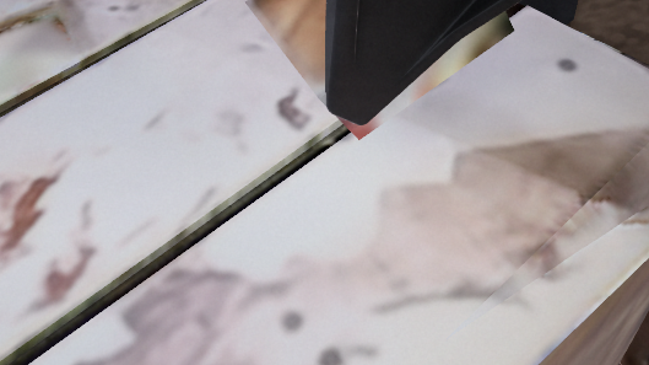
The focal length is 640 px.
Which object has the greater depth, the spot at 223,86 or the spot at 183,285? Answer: the spot at 223,86
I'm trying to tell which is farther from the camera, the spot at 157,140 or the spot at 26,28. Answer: the spot at 26,28
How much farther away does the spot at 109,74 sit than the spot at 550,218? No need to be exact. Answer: 5 cm
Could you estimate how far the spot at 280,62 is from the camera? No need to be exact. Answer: 22 cm
